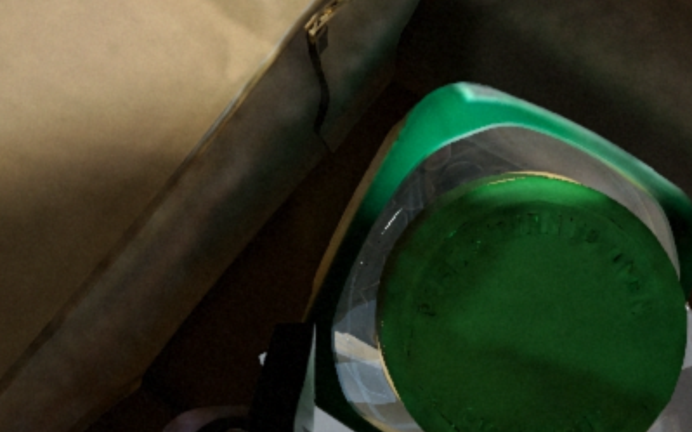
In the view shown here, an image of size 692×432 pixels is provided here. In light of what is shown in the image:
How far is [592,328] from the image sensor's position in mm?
166

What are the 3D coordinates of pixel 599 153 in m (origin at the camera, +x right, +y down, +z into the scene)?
(0.056, -0.014, 0.196)

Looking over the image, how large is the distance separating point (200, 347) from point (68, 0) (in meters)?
0.27

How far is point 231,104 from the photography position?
12.6 cm

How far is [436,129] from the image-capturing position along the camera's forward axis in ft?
0.64

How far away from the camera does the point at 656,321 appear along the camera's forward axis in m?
0.17

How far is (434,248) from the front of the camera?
16.5 centimetres

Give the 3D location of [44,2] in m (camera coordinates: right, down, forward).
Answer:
(-0.037, -0.026, 0.109)

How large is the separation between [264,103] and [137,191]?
0.03 meters

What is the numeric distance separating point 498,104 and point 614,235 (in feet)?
0.15

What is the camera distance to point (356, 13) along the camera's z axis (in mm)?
144

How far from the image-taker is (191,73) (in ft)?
0.40

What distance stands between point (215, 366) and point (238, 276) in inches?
1.50

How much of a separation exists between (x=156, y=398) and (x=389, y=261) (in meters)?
0.21

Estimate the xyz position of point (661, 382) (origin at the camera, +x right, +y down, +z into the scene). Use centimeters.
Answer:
(5.9, 3.1, 16.7)

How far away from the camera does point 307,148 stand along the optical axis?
0.992ft

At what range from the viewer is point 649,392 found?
16.7cm
